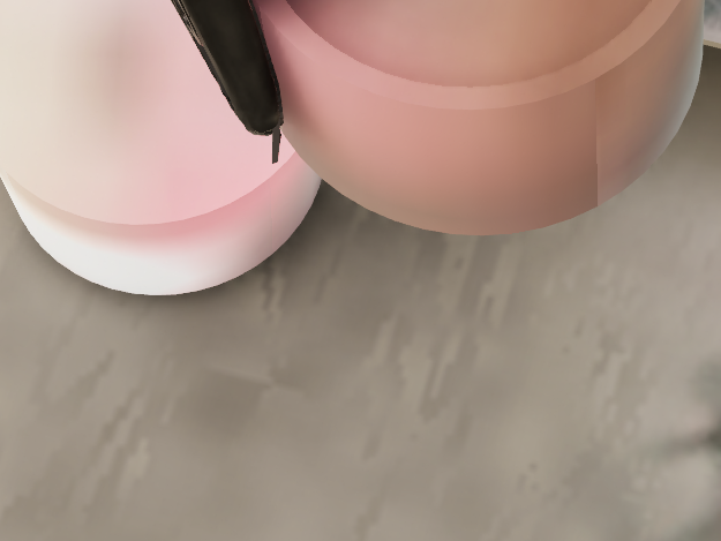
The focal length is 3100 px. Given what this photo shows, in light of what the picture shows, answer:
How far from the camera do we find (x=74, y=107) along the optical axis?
445 mm

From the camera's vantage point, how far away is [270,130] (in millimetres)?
372

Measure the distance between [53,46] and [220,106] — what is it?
26mm

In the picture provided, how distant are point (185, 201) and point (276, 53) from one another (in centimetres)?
7.2

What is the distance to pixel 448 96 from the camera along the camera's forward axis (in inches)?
14.05

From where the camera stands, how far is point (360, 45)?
0.36m

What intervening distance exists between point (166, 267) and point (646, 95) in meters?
0.11

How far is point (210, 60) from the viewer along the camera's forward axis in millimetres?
382

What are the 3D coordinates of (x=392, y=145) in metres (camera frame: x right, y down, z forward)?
(0.004, -0.015, 0.367)

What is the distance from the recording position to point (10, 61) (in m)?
0.45

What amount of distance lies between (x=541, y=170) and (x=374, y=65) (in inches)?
0.96

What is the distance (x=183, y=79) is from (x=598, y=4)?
0.319 feet

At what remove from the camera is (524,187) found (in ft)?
1.22

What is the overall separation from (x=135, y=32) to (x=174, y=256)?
0.108 feet

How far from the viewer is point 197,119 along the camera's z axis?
0.44m

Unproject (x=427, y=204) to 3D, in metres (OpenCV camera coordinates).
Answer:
(0.008, -0.008, 0.377)

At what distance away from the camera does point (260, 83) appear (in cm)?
36.7

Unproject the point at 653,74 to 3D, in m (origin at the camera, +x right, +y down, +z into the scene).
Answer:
(0.035, -0.023, 0.367)
